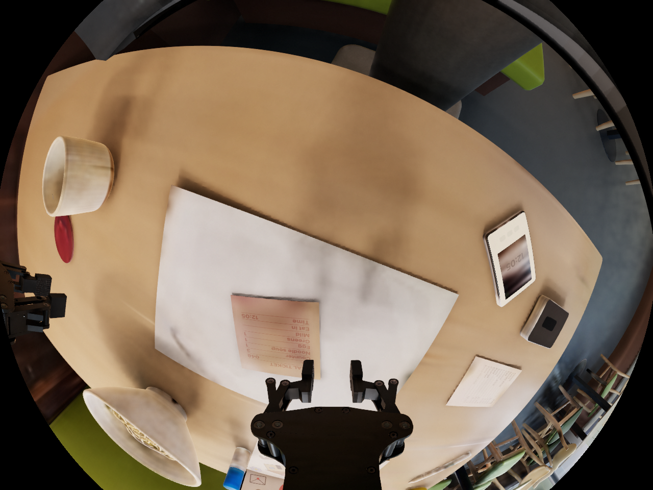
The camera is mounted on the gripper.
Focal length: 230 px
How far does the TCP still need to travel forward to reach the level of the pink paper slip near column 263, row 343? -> About 39 mm.
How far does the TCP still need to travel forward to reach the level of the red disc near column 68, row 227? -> About 41 mm.
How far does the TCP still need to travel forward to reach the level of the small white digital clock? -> About 34 mm.
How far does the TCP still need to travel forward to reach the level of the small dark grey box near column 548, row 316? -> About 24 mm.
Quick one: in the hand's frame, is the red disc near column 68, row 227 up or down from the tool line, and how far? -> Up 120 mm.
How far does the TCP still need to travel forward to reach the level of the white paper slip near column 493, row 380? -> About 41 mm.
